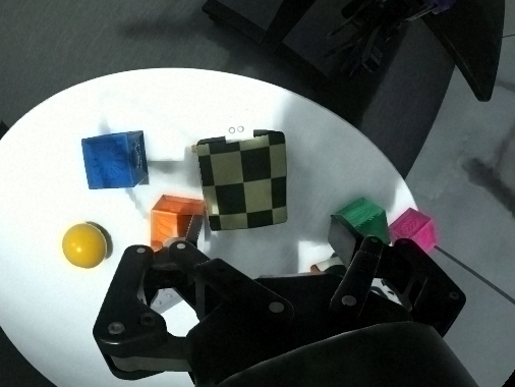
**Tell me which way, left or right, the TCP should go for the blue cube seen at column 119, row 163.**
Pretty sure it's left.

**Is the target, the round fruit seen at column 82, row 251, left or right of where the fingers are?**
The round fruit seen at column 82, row 251? left.

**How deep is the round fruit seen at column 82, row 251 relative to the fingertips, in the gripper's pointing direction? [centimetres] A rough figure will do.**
6 cm forward.

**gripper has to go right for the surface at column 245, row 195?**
no

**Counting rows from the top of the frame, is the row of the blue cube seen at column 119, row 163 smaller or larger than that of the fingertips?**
The row number is smaller for the blue cube seen at column 119, row 163.

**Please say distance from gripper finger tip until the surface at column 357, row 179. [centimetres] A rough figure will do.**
Looks like 19 cm.

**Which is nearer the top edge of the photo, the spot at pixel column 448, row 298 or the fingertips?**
The fingertips are nearer the top of the photo than the spot at pixel column 448, row 298.

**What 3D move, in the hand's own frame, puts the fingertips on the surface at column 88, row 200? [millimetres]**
Go 210 mm to the left, 36 mm down and 115 mm forward.

